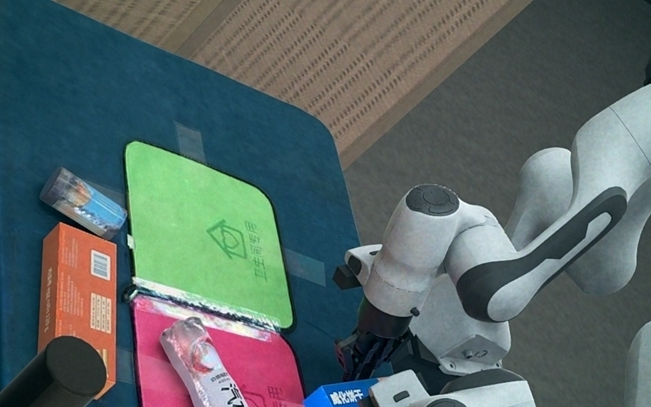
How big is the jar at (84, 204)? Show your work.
True size ≈ 9.3 cm
Edge pixels: (64, 191), (120, 228)
Size in pixels = √((120 - 64)² + (228 - 191)²) = 67 px
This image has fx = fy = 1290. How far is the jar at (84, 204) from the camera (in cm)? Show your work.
Depth = focal length × true size / size in pixels = 1290 × 9.3 / 67 = 179.1 cm
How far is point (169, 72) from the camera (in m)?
2.174
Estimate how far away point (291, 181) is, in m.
2.224
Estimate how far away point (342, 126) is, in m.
2.910
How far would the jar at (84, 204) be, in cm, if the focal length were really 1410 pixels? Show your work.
Depth = focal length × true size / size in pixels = 1410 × 9.3 / 67 = 195.7 cm
